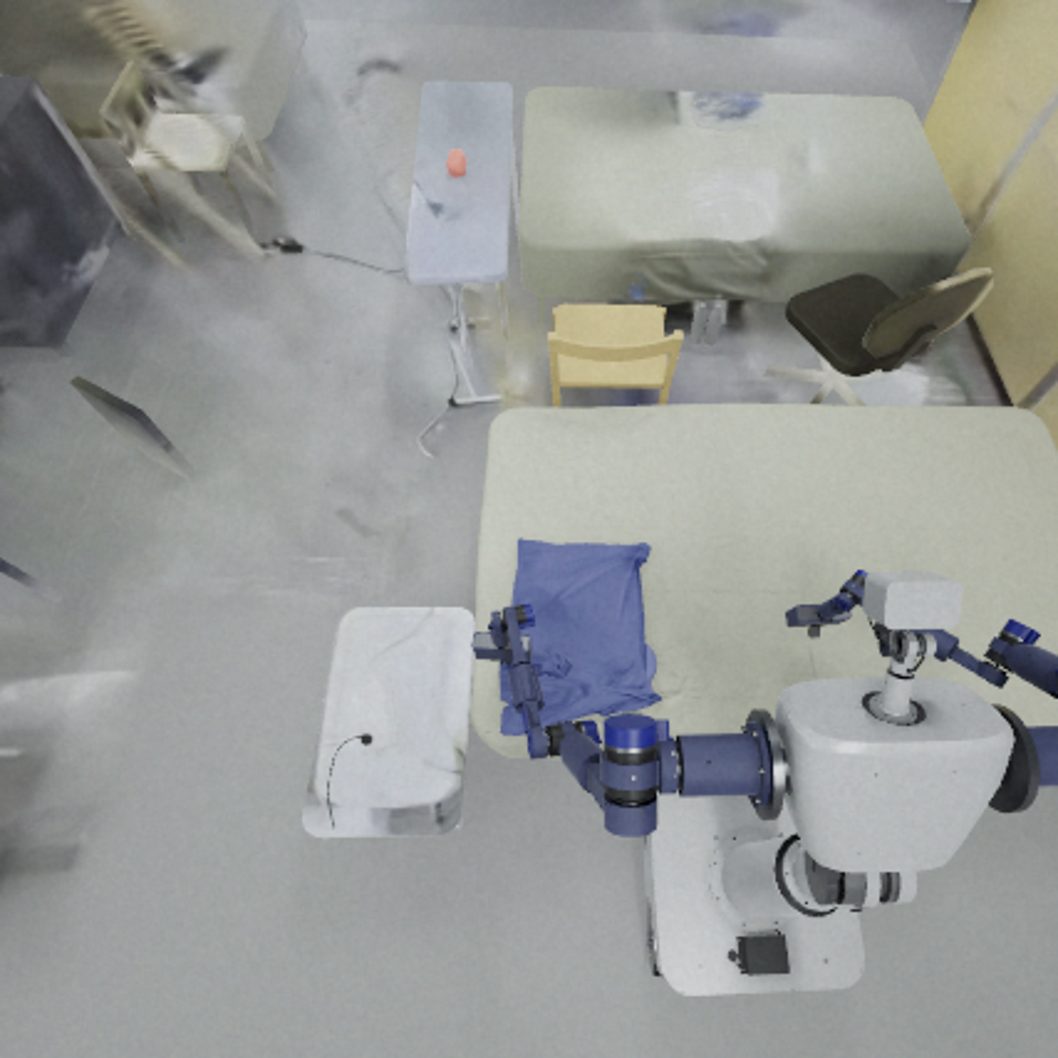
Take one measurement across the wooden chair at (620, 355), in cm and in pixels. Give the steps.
Physical size ≈ 45.6 cm
Endpoints: (550, 355), (678, 355)
Size in the image = 678 − 550 = 128 px
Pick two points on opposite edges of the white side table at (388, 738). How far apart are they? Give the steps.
Physical size ≈ 68.2 cm
Endpoints: (381, 837), (398, 607)
Size in the image = √((398 − 381)² + (837 − 607)²) = 231 px
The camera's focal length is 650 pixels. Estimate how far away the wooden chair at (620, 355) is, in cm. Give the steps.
Distance = focal length × physical size / size in the image = 650 × 45.6 / 128 = 231.6 cm
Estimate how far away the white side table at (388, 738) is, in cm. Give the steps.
Distance = focal length × physical size / size in the image = 650 × 68.2 / 231 = 191.9 cm
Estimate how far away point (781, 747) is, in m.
0.983
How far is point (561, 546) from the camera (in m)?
2.039
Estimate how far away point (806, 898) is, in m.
1.279
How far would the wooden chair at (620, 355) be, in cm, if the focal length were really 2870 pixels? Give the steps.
Distance = focal length × physical size / size in the image = 2870 × 45.6 / 128 = 1022.4 cm
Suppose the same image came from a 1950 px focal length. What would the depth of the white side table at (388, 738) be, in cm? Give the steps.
Distance = focal length × physical size / size in the image = 1950 × 68.2 / 231 = 575.7 cm
